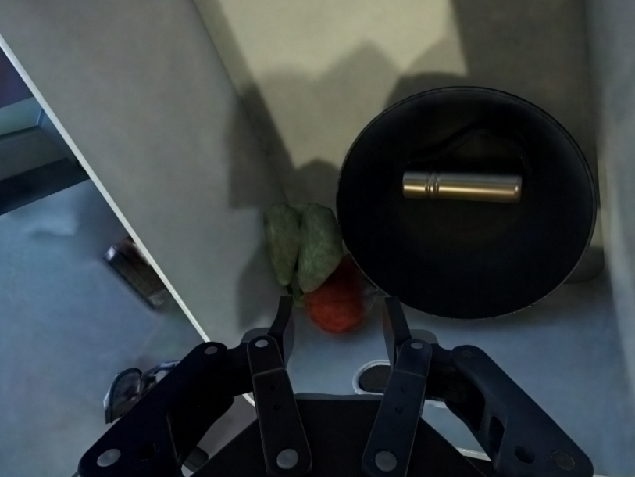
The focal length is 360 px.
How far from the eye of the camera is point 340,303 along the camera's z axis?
318 mm

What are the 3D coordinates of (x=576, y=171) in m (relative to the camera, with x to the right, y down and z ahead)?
(0.162, -0.041, 0.218)

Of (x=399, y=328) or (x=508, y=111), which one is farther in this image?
(x=508, y=111)

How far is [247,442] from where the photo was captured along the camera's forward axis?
10.2cm

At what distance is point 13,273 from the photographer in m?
1.563

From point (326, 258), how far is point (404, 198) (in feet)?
0.317

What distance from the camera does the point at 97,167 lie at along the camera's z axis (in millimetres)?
257

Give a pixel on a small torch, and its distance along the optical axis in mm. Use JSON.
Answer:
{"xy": [434, 188], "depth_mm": 281}

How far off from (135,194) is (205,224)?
0.058 meters

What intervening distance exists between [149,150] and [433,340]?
24.6 cm

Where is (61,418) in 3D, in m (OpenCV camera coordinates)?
(-1.003, 0.714, 1.453)

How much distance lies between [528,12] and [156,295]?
5.833ft

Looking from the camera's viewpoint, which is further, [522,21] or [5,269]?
[5,269]

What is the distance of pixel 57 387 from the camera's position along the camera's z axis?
1.487 meters

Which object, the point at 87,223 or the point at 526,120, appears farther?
the point at 87,223

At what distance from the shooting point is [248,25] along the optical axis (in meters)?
0.321

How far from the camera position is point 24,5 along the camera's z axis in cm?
23.8

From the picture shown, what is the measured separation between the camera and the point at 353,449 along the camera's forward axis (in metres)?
0.098
